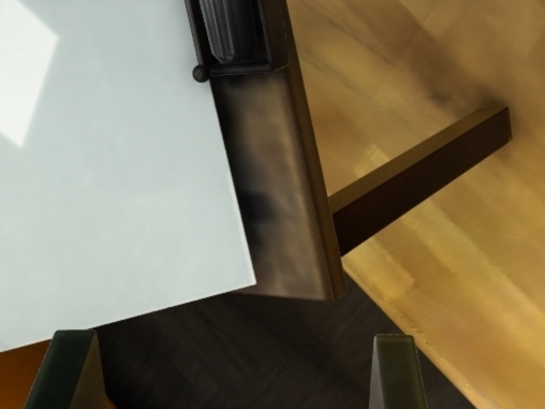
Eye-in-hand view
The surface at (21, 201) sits 202 millimetres from the gripper's fingertips.
